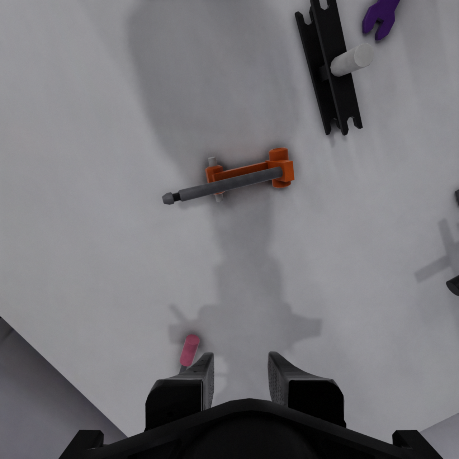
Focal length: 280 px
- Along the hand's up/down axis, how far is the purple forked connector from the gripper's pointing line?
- 25.3 centimetres up
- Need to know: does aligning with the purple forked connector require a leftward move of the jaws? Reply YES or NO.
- NO
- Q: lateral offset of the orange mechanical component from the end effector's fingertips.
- 1.9 centimetres right
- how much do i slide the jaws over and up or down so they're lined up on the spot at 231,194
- 0.6 centimetres left, 12.4 centimetres up
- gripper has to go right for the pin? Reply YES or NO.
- NO
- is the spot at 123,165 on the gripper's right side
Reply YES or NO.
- NO
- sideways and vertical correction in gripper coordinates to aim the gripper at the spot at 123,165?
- 9.0 centimetres left, 14.5 centimetres up
